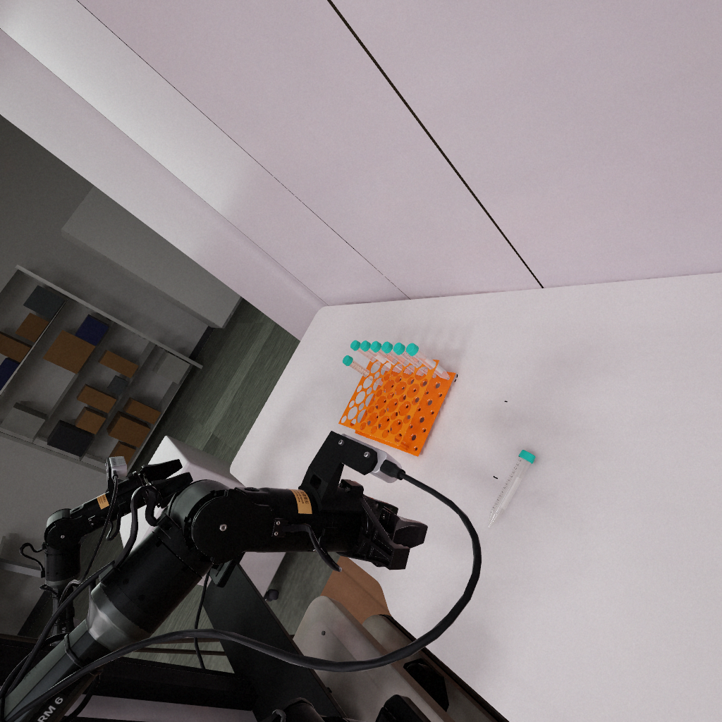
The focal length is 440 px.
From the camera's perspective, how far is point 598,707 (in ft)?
1.422

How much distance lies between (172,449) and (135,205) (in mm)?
1056

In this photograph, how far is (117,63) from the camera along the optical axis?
800 mm

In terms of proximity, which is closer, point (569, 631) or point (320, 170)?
point (569, 631)

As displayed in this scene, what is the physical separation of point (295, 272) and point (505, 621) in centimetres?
105.7

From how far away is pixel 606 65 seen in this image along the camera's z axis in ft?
1.405

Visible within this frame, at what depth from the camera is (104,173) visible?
1.300 meters

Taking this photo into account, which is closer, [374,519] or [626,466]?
[374,519]

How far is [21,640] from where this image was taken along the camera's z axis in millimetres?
1250

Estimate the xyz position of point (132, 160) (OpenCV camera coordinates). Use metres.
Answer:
(-0.618, -0.542, 1.180)

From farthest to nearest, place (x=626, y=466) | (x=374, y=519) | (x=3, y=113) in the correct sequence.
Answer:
(x=3, y=113), (x=626, y=466), (x=374, y=519)

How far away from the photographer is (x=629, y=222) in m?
0.571

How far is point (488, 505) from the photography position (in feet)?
2.075

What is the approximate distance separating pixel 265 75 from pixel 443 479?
27.10 inches

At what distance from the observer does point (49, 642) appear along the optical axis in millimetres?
327

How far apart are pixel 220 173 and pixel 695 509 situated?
3.432 feet

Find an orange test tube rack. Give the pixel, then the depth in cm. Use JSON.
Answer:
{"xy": [405, 430], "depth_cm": 75.7}

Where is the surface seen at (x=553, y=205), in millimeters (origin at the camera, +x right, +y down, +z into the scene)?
(269, -217, 609)
